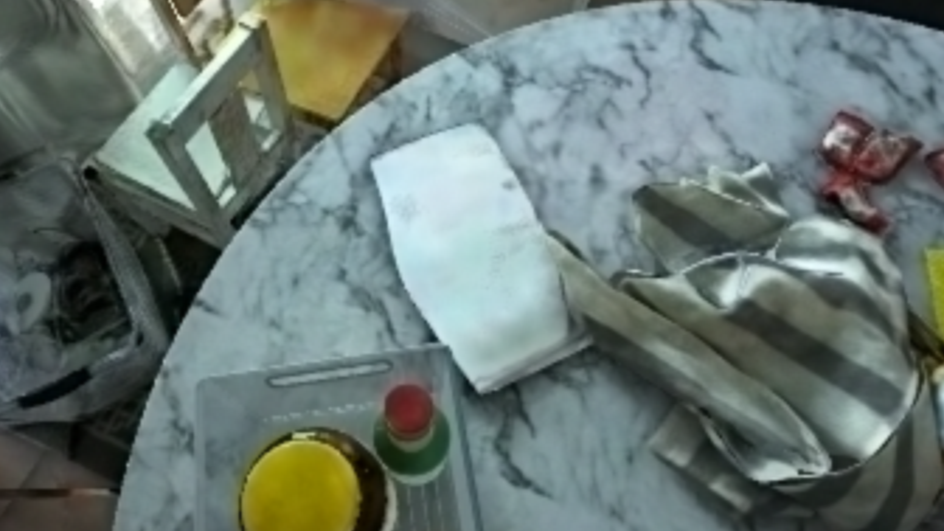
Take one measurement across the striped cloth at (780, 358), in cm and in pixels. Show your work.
True span ≈ 19.4 cm
Edges: (669, 414), (907, 295)
Apparent span = √((907 - 669)² + (414 - 295)²) = 266 px
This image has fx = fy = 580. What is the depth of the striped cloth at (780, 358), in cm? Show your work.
Distance from the camera = focal length · true span / apparent span = 580 · 19.4 / 266 = 42.3 cm
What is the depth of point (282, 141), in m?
1.128
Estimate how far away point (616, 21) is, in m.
0.594
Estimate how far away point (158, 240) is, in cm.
134.9
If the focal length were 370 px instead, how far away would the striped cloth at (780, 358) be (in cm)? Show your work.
Distance from the camera = focal length · true span / apparent span = 370 · 19.4 / 266 = 27.0 cm
